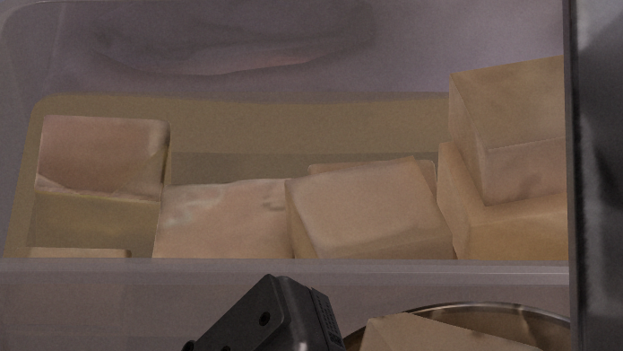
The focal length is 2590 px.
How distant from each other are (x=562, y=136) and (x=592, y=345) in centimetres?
60.3

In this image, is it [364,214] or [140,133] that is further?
[140,133]

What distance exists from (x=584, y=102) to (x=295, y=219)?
549 millimetres

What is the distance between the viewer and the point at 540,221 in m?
1.382

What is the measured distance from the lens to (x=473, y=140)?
1380 millimetres

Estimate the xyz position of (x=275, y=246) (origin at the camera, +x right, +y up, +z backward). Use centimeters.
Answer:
(-2.0, -3.9, -142.6)

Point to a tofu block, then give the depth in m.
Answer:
[100,157], 1.488 m

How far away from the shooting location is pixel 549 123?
137.3cm

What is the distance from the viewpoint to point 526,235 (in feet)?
4.548

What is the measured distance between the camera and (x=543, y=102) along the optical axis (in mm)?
1387

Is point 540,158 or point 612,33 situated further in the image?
point 540,158

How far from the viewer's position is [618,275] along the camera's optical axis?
31.19 inches

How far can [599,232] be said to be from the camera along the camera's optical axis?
0.807 meters

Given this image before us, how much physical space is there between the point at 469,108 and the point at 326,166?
124 millimetres

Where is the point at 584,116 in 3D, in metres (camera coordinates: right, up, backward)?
(0.090, 0.019, -0.852)

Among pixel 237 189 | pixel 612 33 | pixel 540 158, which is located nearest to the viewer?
pixel 612 33

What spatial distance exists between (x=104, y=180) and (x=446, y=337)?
0.332 m

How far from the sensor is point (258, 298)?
885 millimetres
